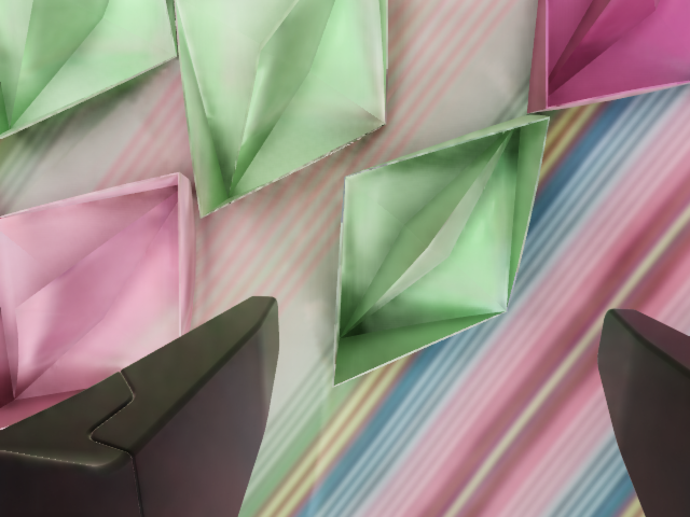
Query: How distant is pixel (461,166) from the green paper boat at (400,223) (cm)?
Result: about 1.8 centimetres
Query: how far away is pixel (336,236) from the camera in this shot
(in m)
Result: about 0.154 metres
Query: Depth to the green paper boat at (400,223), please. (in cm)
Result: about 15.0 centimetres
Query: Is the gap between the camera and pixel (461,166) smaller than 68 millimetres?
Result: nope
